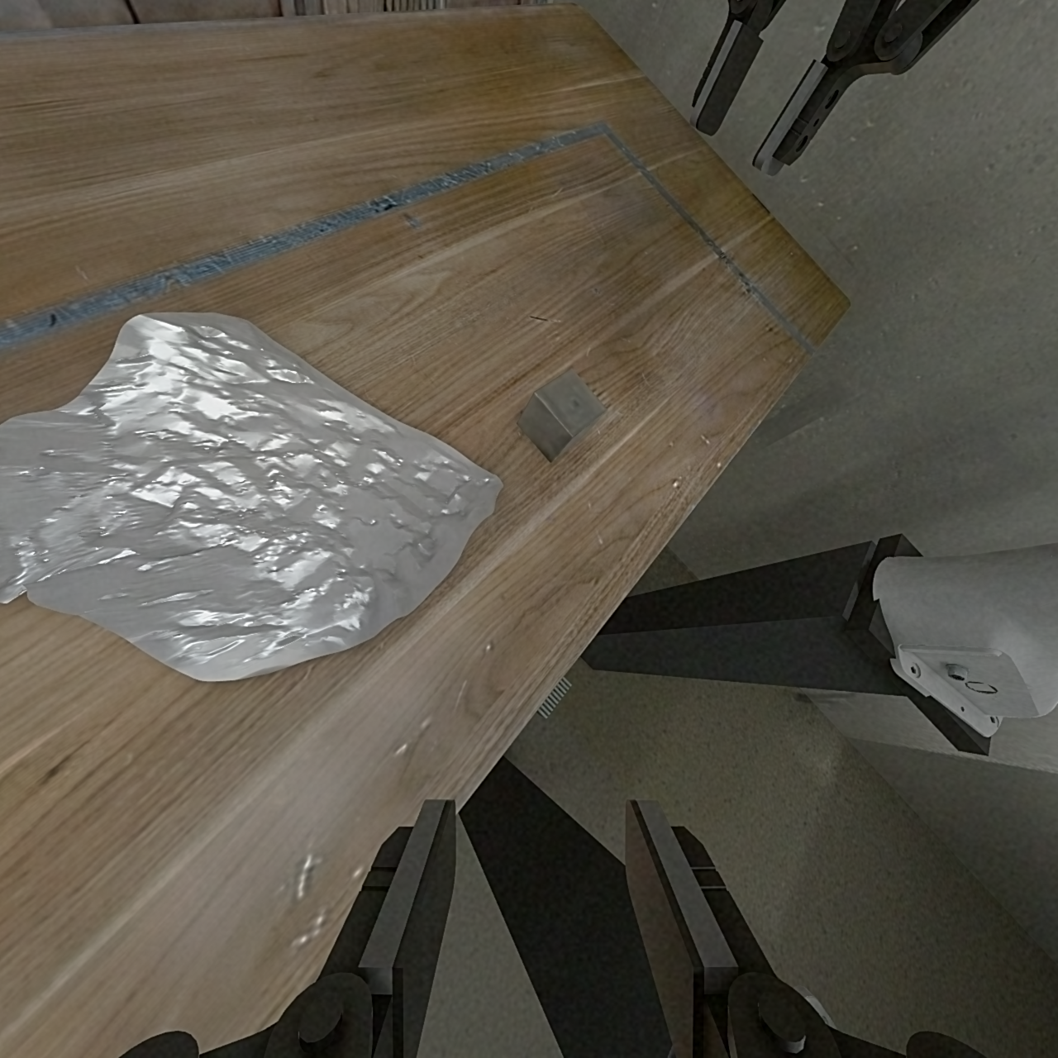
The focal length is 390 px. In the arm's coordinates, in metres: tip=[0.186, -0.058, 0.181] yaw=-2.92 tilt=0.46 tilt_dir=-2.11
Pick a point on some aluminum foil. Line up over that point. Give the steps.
Aluminum foil: pixel (293, 483)
Where the gripper would land: (435, 713)
Gap right in the picture: about -0.119 m
Gap up in the picture: about 0.168 m
Picture right, in the arm's axes = (cos(yaw), sin(yaw)) = (cos(-2.92), sin(-2.92)) = (-0.976, -0.220)
Picture up, in the arm's axes = (-sin(yaw), cos(yaw)) = (0.220, -0.976)
Move = gap right * picture right + gap up * picture up = -0.119 * (-0.976, -0.220) + 0.168 * (0.220, -0.976) = (0.153, -0.138) m
Target = tip + move = (0.186, -0.058) + (0.153, -0.138) = (0.339, -0.196) m
Length of the move = sqrt(0.153^2 + (-0.138)^2) = 0.206 m
Lined up to begin with (within 0.02 m)? 0.206 >= 0.02, so no
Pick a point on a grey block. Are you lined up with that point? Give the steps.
Grey block: pixel (559, 416)
Where the gripper would land: (435, 713)
Gap right in the picture: about 0.086 m
Gap up in the picture: about 0.243 m
Picture right, in the arm's axes = (cos(yaw), sin(yaw)) = (cos(-2.92), sin(-2.92)) = (-0.976, -0.220)
Picture up, in the arm's axes = (-sin(yaw), cos(yaw)) = (0.220, -0.976)
Move = gap right * picture right + gap up * picture up = 0.086 * (-0.976, -0.220) + 0.243 * (0.220, -0.976) = (-0.030, -0.256) m
Target = tip + move = (0.186, -0.058) + (-0.030, -0.256) = (0.156, -0.314) m
Length of the move = sqrt((-0.030)^2 + (-0.256)^2) = 0.258 m
Lined up (within 0.02 m)? 0.258 >= 0.02, so no
